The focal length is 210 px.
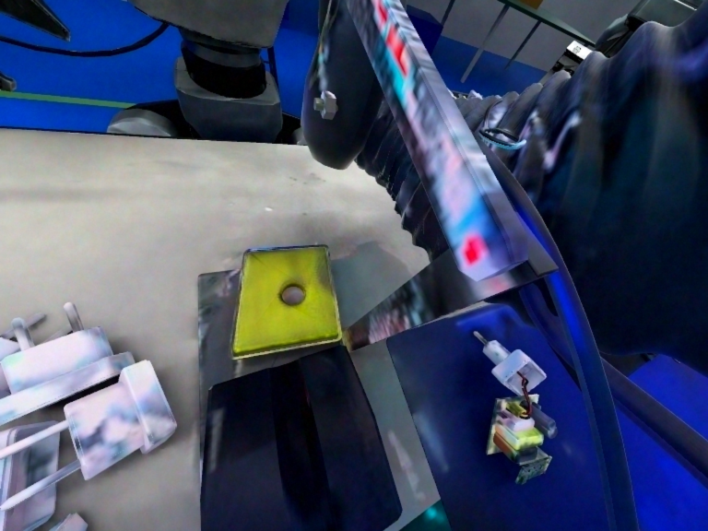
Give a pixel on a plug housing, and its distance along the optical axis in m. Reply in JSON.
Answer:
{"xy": [92, 432], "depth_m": 0.098}

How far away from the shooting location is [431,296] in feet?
0.234

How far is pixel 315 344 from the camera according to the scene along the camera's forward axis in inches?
5.67

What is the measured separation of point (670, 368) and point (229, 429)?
509 millimetres

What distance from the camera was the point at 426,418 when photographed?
169 millimetres

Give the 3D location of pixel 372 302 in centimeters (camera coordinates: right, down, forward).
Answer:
(1.8, 3.6, 20.3)

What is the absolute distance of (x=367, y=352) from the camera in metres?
0.180

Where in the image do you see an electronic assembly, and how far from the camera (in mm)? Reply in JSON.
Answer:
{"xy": [511, 437], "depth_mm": 152}

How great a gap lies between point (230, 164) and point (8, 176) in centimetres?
15.5

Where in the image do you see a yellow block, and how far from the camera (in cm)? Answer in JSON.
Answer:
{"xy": [261, 280], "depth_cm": 15.0}

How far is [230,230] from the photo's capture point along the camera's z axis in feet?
0.641

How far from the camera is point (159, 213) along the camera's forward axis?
184 mm

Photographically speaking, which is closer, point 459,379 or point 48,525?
point 48,525

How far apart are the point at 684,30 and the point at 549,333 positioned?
0.076 meters

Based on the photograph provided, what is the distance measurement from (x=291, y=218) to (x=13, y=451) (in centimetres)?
19.7

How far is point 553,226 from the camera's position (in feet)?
0.187

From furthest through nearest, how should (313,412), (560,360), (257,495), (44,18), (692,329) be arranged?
1. (560,360)
2. (44,18)
3. (313,412)
4. (257,495)
5. (692,329)

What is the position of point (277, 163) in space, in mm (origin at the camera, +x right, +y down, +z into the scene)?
(-91, -120, 250)

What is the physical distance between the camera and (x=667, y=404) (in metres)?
0.248

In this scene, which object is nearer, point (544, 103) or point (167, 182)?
point (544, 103)
